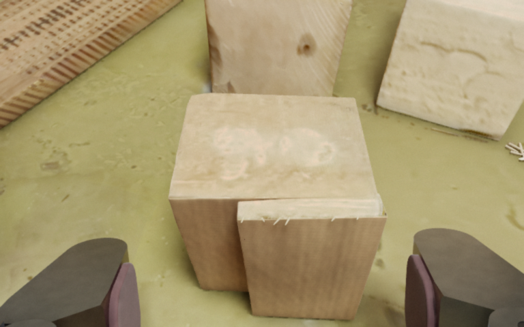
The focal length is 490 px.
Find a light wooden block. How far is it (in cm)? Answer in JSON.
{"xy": [257, 171], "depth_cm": 18.0}
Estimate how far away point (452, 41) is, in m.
0.265
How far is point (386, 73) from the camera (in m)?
0.296
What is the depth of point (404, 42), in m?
0.277
